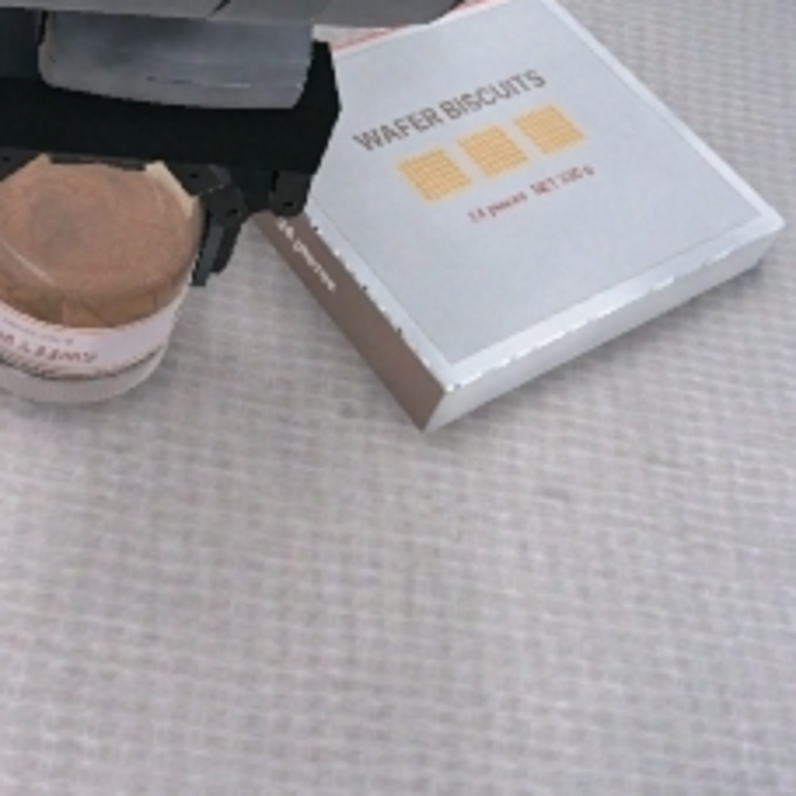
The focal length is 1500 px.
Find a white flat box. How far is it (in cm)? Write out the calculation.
Pixel: (434, 207)
Edge pixels: (371, 35), (611, 338)
Size in pixels = sqrt((611 - 371)^2 + (338 - 35)^2) = 387 px
Actual size: about 17.0 cm
Distance from the camera = focal length * actual size / size in pixels = 1500 * 17.0 / 387 = 65.9 cm
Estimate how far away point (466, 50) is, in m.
0.675
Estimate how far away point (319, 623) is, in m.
0.510
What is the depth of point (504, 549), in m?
0.548
